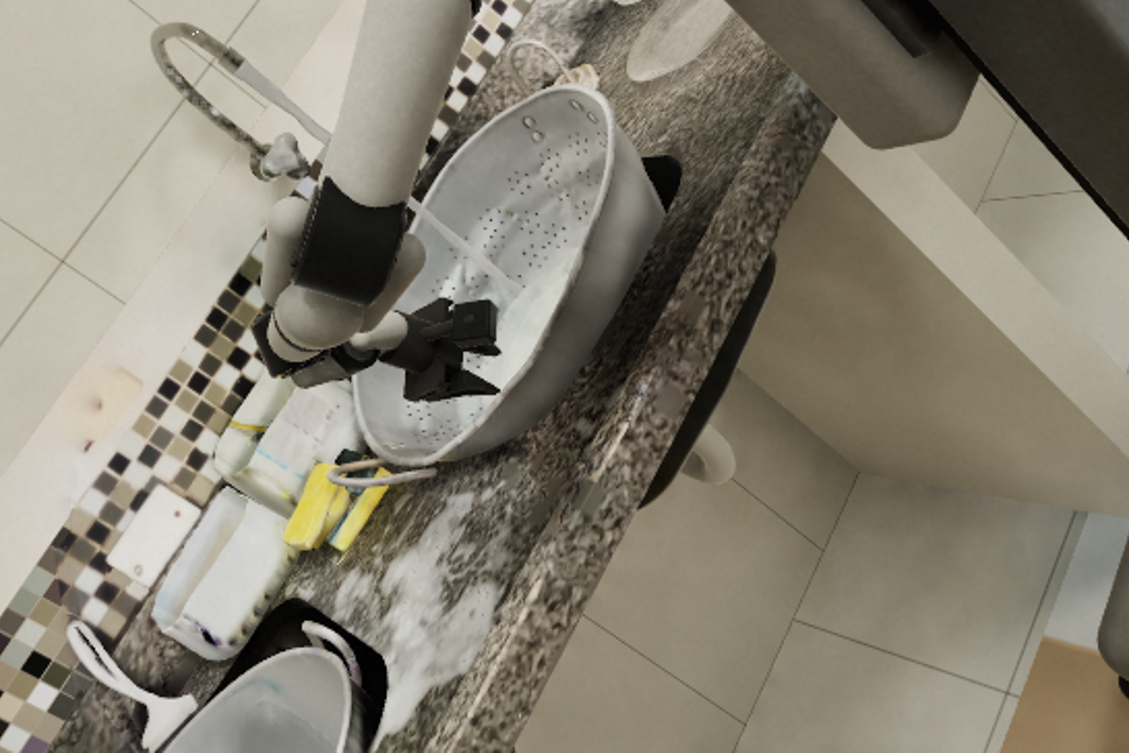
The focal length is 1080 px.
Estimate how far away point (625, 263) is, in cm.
113.2
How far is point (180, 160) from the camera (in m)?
1.450
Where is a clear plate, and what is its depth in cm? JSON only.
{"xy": [708, 11], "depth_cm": 140.5}
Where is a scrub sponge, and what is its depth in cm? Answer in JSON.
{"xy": [342, 536], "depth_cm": 126.4}
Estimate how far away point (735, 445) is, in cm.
185.6
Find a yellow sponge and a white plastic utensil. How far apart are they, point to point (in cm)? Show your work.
Yellow sponge: pixel (311, 516), depth: about 126.1 cm
White plastic utensil: pixel (170, 716), depth: about 132.5 cm
Difference across the image: about 31.6 cm
Depth difference = 132.5 - 126.1 = 6.4 cm
Distance = sqrt(difference across the image^2 + depth difference^2) = sqrt(31.6^2 + 6.4^2) = 32.2 cm
